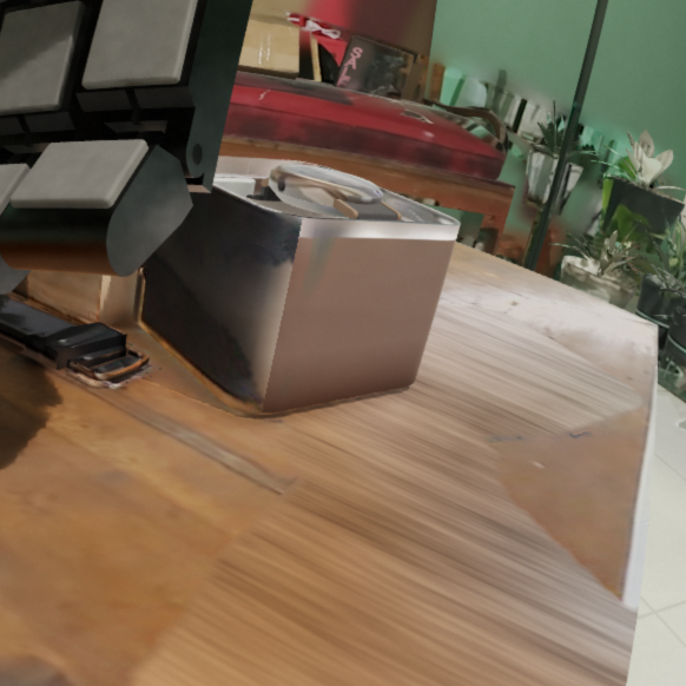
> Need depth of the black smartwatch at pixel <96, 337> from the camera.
roughly 23.8 cm
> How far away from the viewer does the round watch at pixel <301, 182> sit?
roughly 24.0 cm
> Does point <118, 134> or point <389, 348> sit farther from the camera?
point <389, 348>
